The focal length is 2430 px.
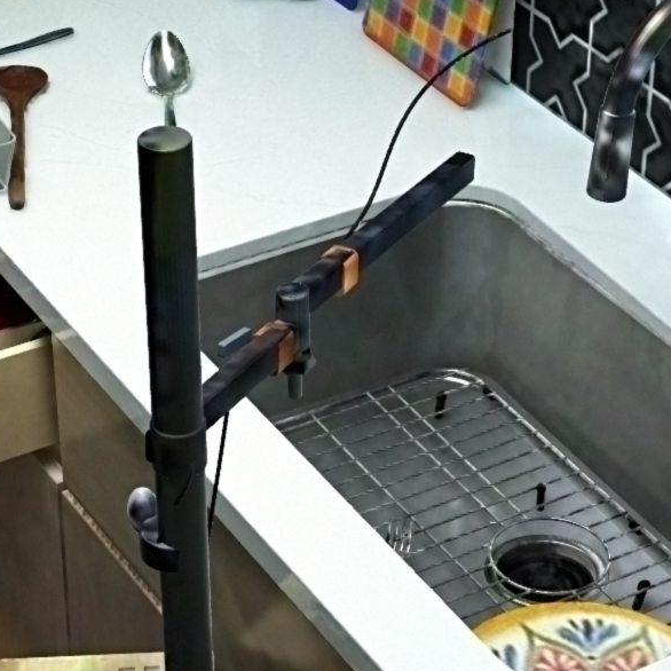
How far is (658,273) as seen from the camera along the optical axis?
8.032ft

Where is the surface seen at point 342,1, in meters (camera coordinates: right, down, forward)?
(0.009, -0.403, 2.936)

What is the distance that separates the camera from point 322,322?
102.43 inches

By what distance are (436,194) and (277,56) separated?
0.878 m

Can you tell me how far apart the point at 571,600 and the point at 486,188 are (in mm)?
463

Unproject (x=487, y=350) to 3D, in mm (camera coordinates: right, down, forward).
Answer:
(167, 17, 2681)

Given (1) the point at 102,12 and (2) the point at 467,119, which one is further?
(1) the point at 102,12

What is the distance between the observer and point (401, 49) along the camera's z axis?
2.816 meters

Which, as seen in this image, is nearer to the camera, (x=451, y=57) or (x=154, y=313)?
(x=154, y=313)

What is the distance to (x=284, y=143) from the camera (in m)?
2.663

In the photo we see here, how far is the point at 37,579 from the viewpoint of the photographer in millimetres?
2735

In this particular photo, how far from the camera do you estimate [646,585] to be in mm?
2378

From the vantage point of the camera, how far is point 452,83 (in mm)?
2738

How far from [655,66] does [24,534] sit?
0.870m

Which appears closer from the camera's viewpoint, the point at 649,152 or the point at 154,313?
the point at 154,313

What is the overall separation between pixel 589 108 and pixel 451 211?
0.195 metres

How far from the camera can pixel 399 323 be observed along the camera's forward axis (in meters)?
2.660
